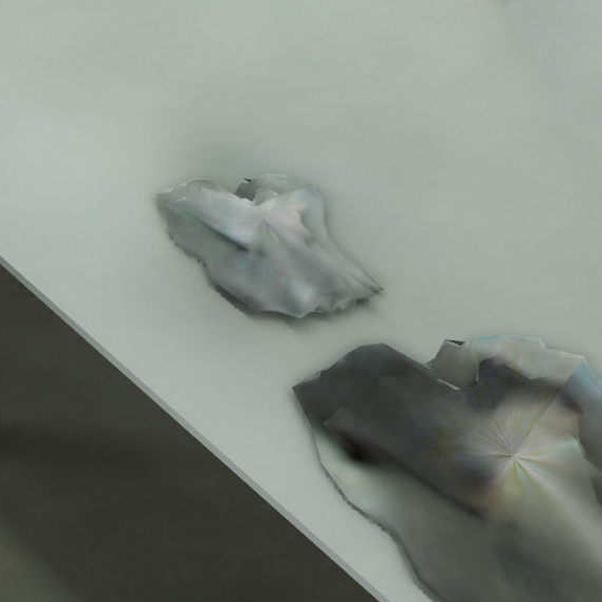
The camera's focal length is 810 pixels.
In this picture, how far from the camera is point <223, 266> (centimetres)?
approx. 77.9 cm

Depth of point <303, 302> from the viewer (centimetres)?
approx. 76.2 cm

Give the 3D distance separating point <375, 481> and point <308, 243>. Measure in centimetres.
approx. 24.3 cm

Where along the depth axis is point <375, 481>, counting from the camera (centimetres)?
approx. 69.5 cm

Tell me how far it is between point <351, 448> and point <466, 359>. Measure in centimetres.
approx. 14.7 cm

